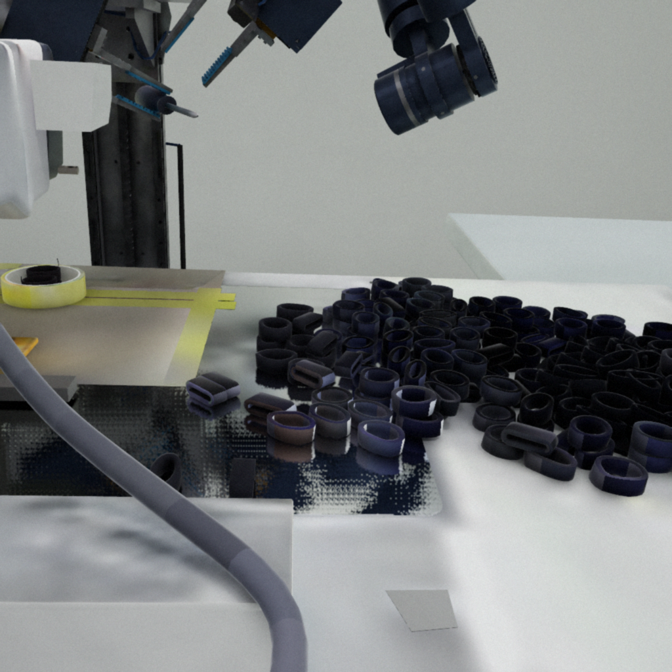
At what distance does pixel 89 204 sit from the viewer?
1338mm

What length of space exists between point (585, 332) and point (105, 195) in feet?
3.118

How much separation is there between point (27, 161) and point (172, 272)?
41.3 centimetres

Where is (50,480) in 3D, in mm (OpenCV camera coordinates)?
(-187, 95, 490)

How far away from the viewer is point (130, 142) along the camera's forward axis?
1.340 metres

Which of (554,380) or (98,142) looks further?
(98,142)

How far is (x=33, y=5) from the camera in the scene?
712 mm

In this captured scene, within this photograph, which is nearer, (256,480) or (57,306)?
(256,480)

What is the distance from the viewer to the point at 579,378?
64.4 centimetres

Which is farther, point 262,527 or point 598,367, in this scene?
point 598,367

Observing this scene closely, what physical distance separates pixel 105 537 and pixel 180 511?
0.038 meters

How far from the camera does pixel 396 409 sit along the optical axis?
0.573m

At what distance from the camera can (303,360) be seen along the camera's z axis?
629 mm

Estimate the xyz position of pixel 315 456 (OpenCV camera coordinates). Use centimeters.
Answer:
(-1.4, 8.6, 53.5)

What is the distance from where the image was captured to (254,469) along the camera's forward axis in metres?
0.489

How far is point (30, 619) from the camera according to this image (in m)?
0.269

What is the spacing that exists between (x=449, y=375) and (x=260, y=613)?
0.383m
